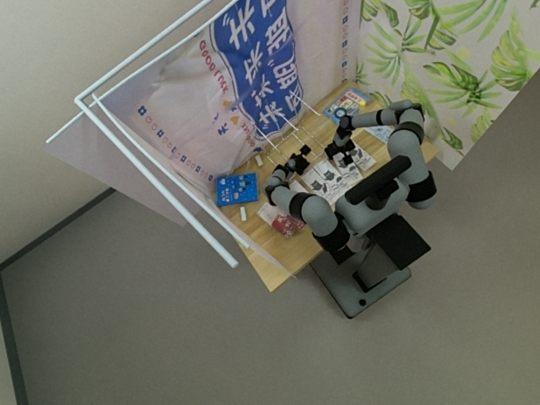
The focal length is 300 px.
What is the distance between the camera and the colourful book at pixel (343, 101)? No need to be exact. Reply in plain English. 5 feet from the camera.
What's the z-distance of the blue book at pixel (234, 190) from the camera? No need to be exact. Reply in plain English. Maybe 5 feet.
What's the camera depth reading for the red white ruler packet at pixel (265, 211)? No need to be exact. Reply in plain English. That's 5 feet.
Estimate the distance that separates the red white ruler packet at pixel (265, 211) and point (3, 44). No need to be exact. Reply in plain English. It comes to 5 feet.
How far away does the white owl ruler packet at pixel (328, 173) sit from the point where this was shot? No need to be exact. Reply in plain English. The white owl ruler packet at pixel (328, 173) sits about 5 feet away.
